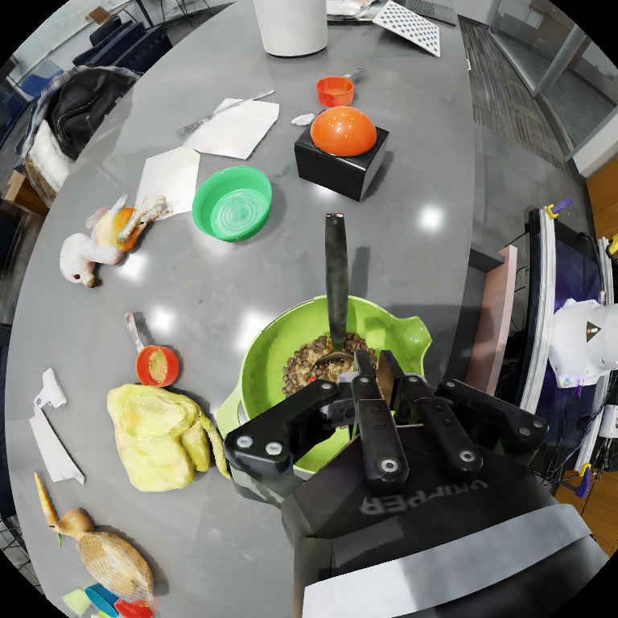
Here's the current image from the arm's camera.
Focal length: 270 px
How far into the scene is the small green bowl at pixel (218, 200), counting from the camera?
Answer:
390 mm
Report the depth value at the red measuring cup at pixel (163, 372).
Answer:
354 mm
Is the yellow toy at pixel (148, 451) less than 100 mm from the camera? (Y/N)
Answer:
N
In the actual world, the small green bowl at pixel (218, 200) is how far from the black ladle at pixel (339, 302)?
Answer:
272 mm
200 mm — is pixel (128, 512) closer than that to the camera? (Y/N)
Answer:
N
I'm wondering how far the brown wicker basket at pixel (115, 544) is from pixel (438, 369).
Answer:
656 mm
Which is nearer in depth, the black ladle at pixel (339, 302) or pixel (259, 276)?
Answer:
The black ladle at pixel (339, 302)
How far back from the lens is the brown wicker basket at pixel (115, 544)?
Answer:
272 mm
